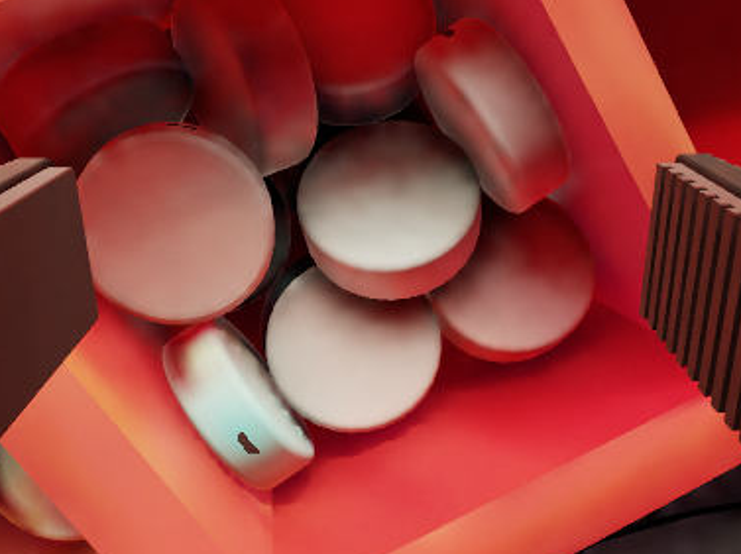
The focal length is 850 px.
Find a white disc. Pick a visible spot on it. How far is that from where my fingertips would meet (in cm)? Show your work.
Where the fingertips would meet: at (371, 225), depth ~ 12.4 cm
White disc: at (484, 63), depth ~ 19.8 cm
Forward = object depth - fingertip depth = 19.8 - 12.4 = 7.4 cm
Right of the fingertips ~ 2.2 cm
Down from the fingertips ~ -5.1 cm
Total distance = sqrt(forward**2 + right**2 + down**2) = sqrt(7.4**2 + 2.2**2 + (-5.1)**2) = 9.3 cm
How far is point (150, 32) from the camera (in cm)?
21.1
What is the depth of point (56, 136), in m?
0.207
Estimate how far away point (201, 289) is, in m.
0.215
